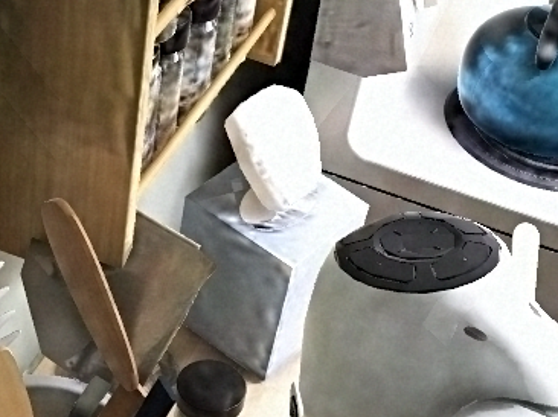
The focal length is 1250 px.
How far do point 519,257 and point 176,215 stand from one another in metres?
0.409

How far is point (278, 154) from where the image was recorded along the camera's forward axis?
3.187 feet

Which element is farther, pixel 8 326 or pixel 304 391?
pixel 8 326

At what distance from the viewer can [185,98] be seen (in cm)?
92.9

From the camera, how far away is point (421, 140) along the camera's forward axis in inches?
52.76

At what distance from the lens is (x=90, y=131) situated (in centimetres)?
74.6

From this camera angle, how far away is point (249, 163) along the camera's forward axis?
96.0 centimetres

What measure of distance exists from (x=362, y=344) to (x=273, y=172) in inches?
18.44

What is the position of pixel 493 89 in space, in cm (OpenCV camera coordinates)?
(22.3, -12.4, 130.5)

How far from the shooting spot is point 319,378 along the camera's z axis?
0.534 m

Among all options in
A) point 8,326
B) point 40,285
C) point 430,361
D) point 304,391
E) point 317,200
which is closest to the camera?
point 430,361

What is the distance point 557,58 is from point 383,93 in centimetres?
19.7

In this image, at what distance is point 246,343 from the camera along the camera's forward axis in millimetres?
1031

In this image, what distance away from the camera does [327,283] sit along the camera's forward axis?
0.521 m

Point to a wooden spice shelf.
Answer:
(41, 25)

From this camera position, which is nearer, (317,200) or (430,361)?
(430,361)

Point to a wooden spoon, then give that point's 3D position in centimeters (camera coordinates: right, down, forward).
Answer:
(101, 315), at (-10.2, 6.2, 71.8)

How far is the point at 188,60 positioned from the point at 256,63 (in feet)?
1.817

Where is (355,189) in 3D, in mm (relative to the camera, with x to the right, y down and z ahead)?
(82, -20, 1327)
